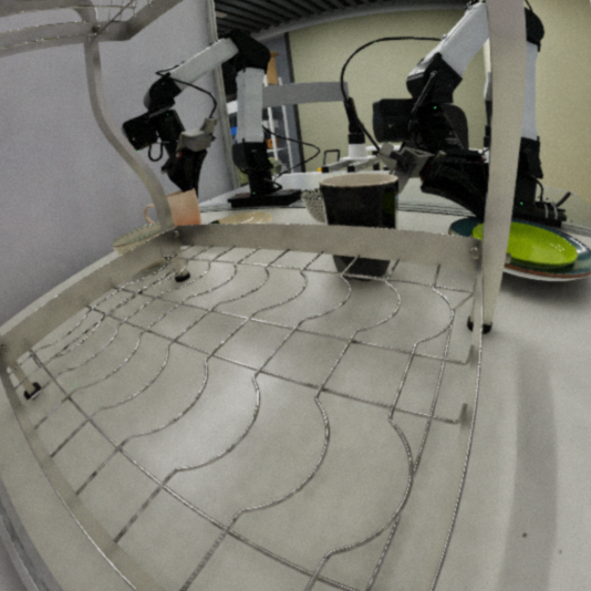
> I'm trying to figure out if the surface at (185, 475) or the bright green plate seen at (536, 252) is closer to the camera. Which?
The surface at (185, 475)
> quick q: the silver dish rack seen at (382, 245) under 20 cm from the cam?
No
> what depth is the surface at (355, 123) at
About 123.6 cm
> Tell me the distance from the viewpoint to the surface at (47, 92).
About 46.4 cm
